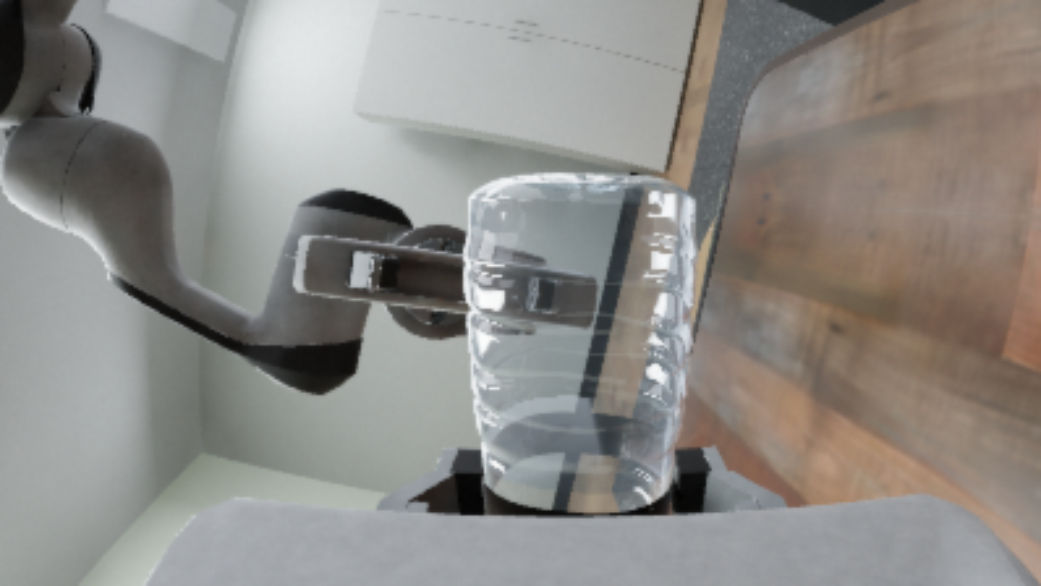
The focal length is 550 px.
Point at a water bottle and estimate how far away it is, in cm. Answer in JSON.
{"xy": [568, 336], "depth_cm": 12.0}
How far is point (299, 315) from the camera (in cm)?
41.1
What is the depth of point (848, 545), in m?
0.104
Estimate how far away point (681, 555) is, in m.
0.106
